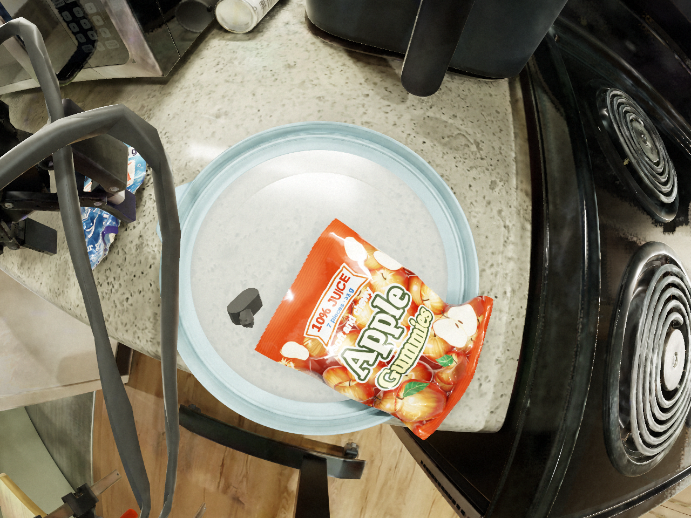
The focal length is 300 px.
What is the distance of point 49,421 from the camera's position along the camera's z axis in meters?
0.802

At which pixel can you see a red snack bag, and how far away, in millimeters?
[379,320], 177 millimeters

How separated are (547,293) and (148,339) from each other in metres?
0.305

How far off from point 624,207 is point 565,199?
80 millimetres

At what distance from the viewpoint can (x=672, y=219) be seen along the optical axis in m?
0.193

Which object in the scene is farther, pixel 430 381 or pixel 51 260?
pixel 51 260

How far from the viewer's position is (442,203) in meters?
0.214

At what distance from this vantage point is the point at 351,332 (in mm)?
176

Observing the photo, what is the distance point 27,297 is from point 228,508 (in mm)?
1041

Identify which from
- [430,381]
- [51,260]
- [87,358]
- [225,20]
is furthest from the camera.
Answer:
[87,358]

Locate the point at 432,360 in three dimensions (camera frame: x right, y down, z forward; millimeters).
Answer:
(49, 57, 158)

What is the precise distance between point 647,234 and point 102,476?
6.065 feet

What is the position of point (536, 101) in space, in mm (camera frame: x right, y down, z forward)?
(205, -169, 246)

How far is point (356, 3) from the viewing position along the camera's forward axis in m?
0.195

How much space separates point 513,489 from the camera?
0.148 metres

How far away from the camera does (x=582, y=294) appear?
0.157 m

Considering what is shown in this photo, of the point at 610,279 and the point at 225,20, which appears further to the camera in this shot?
the point at 225,20

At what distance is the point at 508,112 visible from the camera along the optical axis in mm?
255
